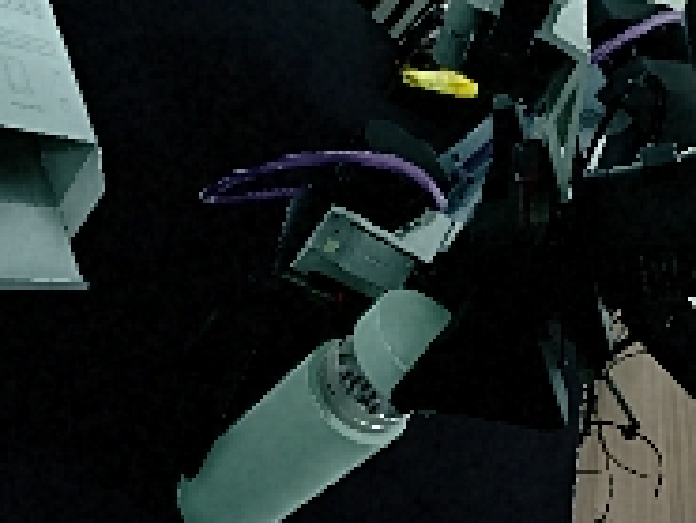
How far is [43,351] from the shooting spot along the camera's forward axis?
44.0cm

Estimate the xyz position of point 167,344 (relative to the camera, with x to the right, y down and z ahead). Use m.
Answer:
(-0.107, 0.059, 0.486)

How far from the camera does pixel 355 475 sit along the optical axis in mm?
498

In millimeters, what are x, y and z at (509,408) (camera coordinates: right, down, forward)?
(71, 63, 271)

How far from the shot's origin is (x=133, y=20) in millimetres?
674

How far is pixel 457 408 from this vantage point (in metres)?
0.284

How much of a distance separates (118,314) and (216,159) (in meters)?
0.190

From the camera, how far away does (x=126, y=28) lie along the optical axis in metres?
0.662

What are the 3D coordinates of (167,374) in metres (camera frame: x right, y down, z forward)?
(-0.105, 0.077, 0.471)

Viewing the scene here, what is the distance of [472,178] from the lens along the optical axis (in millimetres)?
487

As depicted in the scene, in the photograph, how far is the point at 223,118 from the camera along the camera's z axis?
0.664m

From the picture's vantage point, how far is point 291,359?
0.451m

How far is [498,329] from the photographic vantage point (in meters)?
0.252
